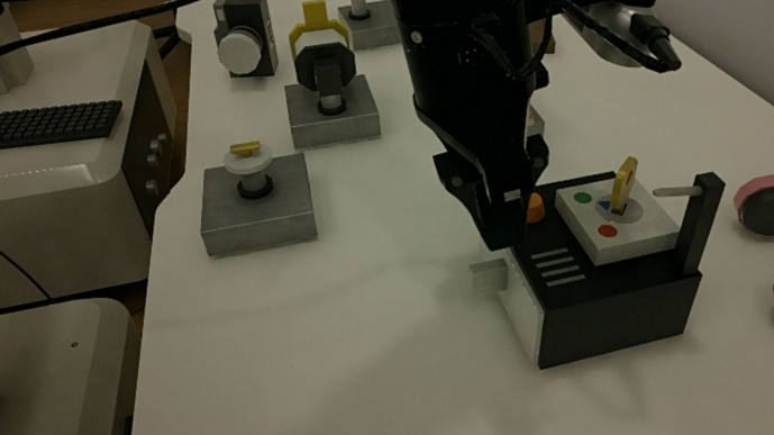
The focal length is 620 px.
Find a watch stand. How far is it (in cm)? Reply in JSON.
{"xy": [313, 114], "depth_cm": 58.6}
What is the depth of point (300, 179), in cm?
50.5
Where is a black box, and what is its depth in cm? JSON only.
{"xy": [599, 282], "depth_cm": 36.7}
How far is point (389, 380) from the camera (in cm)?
38.3
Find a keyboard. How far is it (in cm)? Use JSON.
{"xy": [62, 117], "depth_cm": 126.4}
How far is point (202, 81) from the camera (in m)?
0.70
